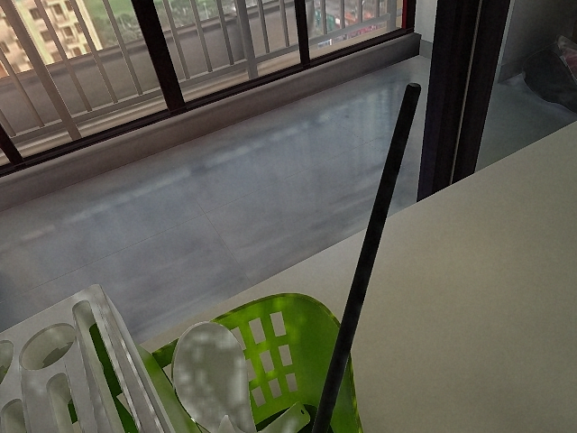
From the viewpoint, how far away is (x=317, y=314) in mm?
228

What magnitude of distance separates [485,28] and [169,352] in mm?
666

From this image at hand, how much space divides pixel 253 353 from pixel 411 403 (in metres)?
0.138

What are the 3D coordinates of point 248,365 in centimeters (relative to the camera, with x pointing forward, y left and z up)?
(34.6, 3.4, -12.5)

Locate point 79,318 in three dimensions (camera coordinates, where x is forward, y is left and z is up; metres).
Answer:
(0.167, 0.084, -0.041)

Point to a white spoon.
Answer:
(207, 373)

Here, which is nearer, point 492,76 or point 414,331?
point 414,331

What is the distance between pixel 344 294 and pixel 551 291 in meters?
0.180

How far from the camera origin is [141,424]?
126mm

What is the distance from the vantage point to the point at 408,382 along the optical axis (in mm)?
319

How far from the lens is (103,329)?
6.05 inches

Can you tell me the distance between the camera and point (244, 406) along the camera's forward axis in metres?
0.234

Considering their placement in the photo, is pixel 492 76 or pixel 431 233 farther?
pixel 492 76

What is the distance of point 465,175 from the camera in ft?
2.740

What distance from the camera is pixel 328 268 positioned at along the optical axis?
0.415 m

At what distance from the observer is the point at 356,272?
16.6cm

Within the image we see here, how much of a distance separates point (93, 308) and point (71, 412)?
0.243ft

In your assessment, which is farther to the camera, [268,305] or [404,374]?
[404,374]
